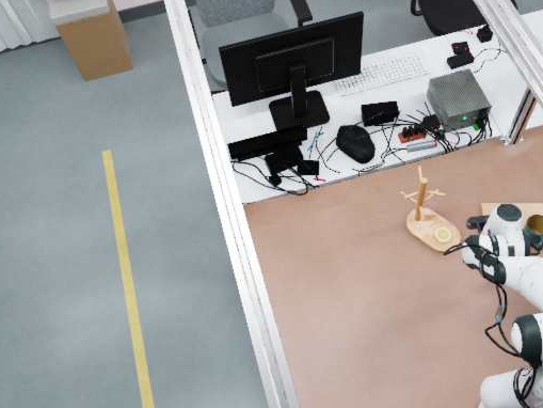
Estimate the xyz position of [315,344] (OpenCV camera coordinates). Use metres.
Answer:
(0.154, 0.492, 2.069)

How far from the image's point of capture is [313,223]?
2.31 m

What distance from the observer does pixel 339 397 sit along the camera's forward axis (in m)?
1.97

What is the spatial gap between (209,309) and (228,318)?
0.367 feet

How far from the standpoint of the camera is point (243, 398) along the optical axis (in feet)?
8.93

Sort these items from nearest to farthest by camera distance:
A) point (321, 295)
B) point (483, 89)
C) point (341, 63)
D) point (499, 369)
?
point (499, 369) → point (321, 295) → point (341, 63) → point (483, 89)

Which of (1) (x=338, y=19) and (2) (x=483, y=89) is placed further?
(2) (x=483, y=89)

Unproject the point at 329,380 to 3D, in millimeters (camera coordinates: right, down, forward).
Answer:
(196, 600, 2004)

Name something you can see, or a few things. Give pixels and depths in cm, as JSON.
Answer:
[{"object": "control box", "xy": [449, 96], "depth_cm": 241.2}, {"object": "monitor", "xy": [307, 63], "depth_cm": 232.0}, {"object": "long black box", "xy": [258, 147], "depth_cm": 244.1}, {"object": "keyboard", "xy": [395, 75], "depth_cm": 262.3}, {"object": "wooden cup rack", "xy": [427, 226], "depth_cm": 223.5}]

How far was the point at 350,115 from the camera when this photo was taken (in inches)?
100.58

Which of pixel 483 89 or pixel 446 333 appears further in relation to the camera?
pixel 483 89

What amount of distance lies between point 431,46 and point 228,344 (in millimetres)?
1696

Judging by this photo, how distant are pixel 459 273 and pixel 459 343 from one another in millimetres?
259

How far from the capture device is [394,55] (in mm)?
2704

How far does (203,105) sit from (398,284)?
4.344 feet

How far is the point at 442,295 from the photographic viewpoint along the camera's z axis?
2115 millimetres

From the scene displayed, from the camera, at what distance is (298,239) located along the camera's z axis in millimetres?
2276

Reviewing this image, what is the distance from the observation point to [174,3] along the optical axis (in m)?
1.20
